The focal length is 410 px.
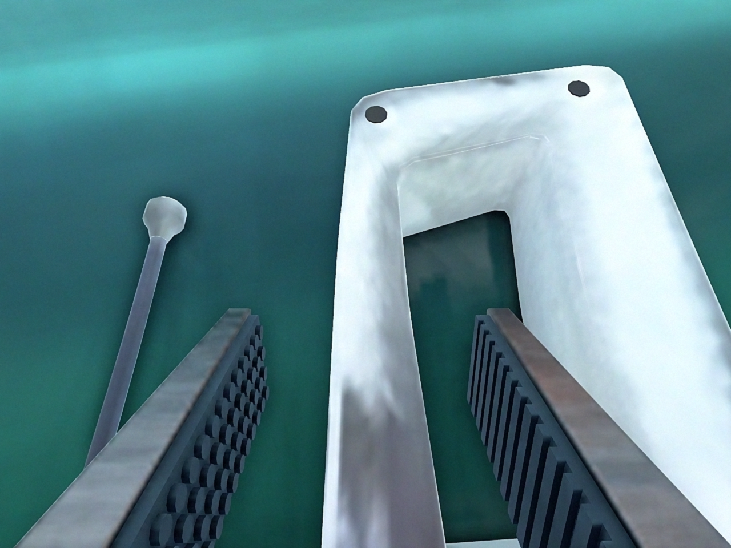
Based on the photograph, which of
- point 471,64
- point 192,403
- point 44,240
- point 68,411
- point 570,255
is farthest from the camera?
point 471,64

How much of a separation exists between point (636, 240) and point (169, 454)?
0.104 m

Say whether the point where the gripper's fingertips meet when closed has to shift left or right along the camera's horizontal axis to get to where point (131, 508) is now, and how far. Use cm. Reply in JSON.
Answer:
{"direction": "left", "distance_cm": 2.6}

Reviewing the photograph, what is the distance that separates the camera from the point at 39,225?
14.6 cm

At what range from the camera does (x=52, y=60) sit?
6.99 inches

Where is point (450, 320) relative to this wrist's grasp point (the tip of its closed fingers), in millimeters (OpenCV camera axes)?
(27, -4, 38)

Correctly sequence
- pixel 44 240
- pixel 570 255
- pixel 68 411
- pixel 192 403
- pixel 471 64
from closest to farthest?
1. pixel 192 403
2. pixel 570 255
3. pixel 68 411
4. pixel 44 240
5. pixel 471 64

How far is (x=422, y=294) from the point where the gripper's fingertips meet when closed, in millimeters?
46

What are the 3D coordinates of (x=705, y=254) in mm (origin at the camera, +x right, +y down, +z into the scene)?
(116, -7, 141)

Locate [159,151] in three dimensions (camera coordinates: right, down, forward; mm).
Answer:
(-79, -47, 159)

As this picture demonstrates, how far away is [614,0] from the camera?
0.192 m

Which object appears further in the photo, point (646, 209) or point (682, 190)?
point (682, 190)

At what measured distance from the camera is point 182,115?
0.543 ft

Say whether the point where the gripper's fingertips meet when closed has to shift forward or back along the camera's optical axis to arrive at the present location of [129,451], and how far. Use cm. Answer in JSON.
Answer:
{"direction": "back", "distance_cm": 4.3}

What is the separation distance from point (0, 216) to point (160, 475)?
0.151 m

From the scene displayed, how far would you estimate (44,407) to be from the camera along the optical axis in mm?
122

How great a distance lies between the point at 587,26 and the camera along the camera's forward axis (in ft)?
0.607

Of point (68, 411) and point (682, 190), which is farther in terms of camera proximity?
point (682, 190)

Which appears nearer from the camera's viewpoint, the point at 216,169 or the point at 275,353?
the point at 275,353

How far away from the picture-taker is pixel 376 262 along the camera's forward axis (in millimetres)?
94

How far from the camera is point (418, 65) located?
17.6 cm

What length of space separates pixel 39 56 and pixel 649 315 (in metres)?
0.244

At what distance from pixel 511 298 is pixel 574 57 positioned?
117mm

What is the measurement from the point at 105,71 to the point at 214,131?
6.0 cm

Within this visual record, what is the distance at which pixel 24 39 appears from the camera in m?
0.183

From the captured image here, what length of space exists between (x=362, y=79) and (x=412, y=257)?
84 mm

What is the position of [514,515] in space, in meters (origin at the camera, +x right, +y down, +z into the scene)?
(0.024, 0.039, 0.066)
